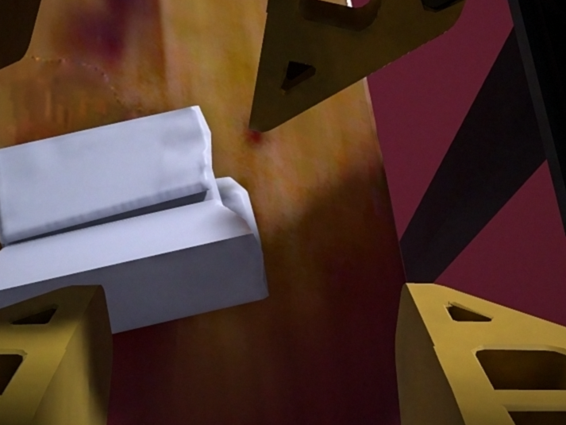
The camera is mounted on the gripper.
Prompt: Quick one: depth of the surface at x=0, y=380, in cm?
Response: roughly 8.6 centimeters

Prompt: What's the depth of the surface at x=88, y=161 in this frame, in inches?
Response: roughly 12.8 inches

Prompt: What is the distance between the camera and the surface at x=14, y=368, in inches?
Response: roughly 3.3 inches

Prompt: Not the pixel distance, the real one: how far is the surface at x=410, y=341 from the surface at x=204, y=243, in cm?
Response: roughly 18.6 centimeters

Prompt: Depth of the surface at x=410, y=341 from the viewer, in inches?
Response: roughly 4.0 inches

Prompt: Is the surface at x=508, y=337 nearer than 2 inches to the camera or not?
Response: nope

